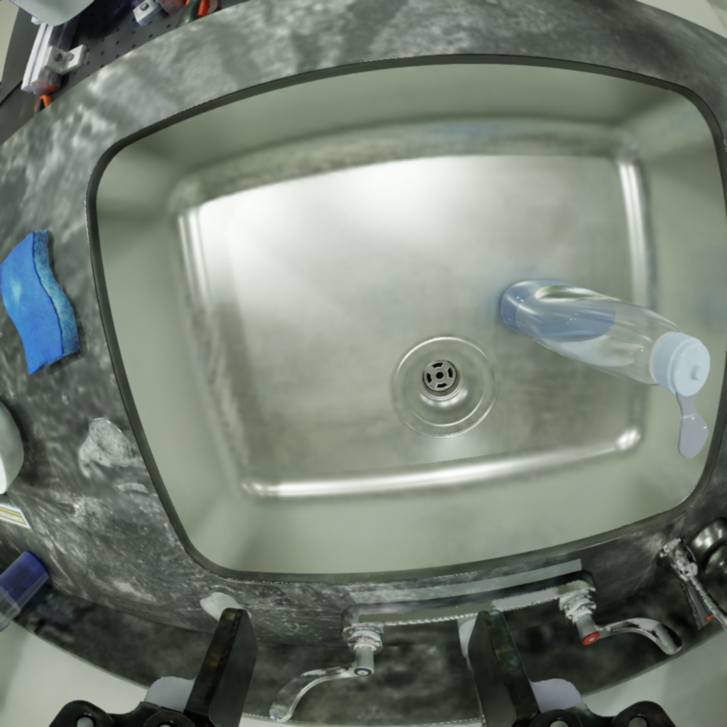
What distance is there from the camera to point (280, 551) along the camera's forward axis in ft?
1.099

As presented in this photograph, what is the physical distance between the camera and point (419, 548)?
0.317 meters

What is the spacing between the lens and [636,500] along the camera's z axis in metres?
0.295

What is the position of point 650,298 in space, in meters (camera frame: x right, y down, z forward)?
(0.326, -0.074, 0.321)

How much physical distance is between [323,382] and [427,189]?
0.746ft

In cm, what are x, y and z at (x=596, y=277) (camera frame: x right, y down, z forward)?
(25.4, -9.3, 33.6)

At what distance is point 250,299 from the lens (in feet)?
1.211

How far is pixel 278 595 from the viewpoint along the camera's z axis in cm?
29.7

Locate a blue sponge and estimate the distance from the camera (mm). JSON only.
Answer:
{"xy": [35, 313], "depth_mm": 214}

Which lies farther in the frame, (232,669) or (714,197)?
(714,197)

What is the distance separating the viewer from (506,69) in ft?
0.615

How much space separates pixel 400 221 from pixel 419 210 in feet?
0.073

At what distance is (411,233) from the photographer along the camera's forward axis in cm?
34.2

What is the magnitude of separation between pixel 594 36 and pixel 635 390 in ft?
1.244

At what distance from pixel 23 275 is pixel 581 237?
1.760 feet

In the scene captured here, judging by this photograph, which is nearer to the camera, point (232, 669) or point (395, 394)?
point (232, 669)

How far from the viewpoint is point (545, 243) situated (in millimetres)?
333

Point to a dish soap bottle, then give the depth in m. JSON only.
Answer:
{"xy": [613, 336], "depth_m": 0.173}

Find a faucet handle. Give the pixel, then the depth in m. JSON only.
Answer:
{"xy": [669, 642], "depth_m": 0.180}

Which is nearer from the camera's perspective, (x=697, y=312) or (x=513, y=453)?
(x=697, y=312)
